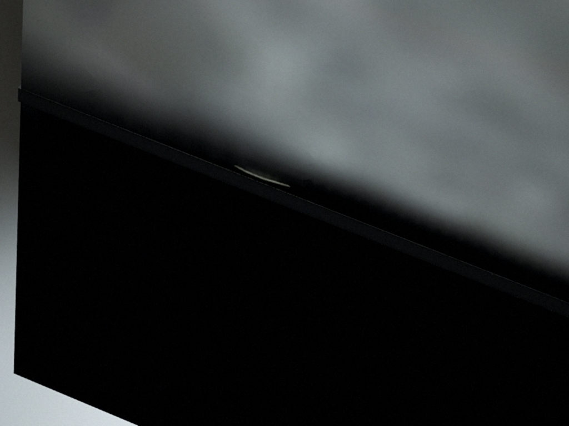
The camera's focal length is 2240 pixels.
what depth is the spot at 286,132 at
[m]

It's 4.24 m away.

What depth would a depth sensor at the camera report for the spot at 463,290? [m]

It's roughly 4.32 m from the lens.

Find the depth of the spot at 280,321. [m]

Close to 4.62 m.

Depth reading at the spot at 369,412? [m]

Looks like 4.69 m.

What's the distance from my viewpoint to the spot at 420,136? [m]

Approximately 4.10 m.

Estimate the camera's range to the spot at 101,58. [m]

It's about 4.31 m away.

